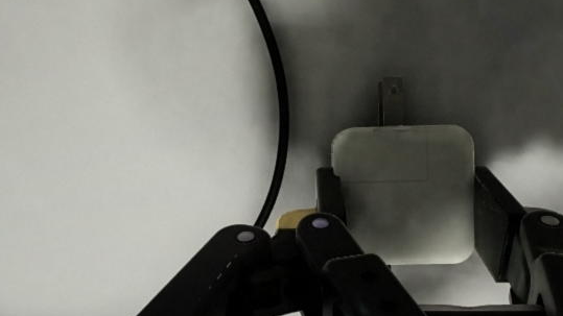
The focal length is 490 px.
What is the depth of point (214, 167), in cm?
18.4
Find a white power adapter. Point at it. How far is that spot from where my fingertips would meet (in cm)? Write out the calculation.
Where the fingertips would meet: pixel (397, 189), depth: about 16.9 cm
White power adapter: pixel (398, 207), depth: about 15.3 cm
Ahead = object depth - fingertip depth = 15.3 - 16.9 = -1.6 cm
Right of the fingertips: about -0.3 cm
Down from the fingertips: about 0.4 cm
Straight-line distance = sqrt(ahead^2 + right^2 + down^2) = sqrt((-1.6)^2 + (-0.3)^2 + 0.4^2) = 1.7 cm
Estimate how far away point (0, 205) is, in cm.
19.0
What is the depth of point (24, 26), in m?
0.18
